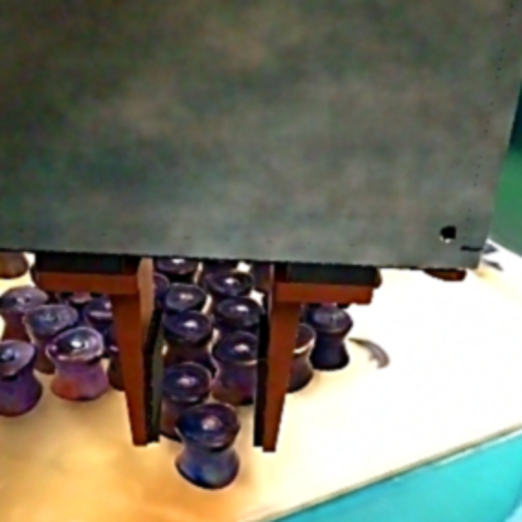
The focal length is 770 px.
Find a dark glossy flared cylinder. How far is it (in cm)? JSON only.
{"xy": [206, 458], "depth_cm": 26.4}
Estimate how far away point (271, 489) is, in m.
0.269
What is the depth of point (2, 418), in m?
0.298
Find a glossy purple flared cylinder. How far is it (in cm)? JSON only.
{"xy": [17, 396], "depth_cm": 29.8}
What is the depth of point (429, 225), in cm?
19.2
